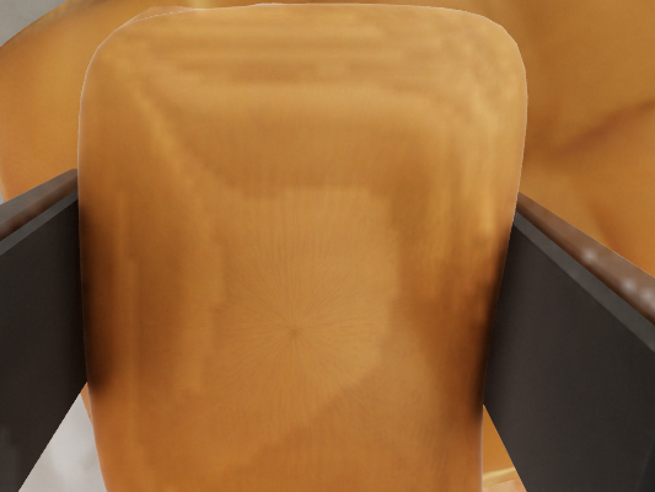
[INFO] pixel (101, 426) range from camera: 8 centimetres
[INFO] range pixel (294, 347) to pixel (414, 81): 4 centimetres
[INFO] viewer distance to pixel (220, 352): 7 centimetres
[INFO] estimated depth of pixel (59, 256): 7 centimetres
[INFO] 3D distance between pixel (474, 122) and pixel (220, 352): 4 centimetres
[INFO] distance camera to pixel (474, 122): 7 centimetres
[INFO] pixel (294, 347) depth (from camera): 7 centimetres
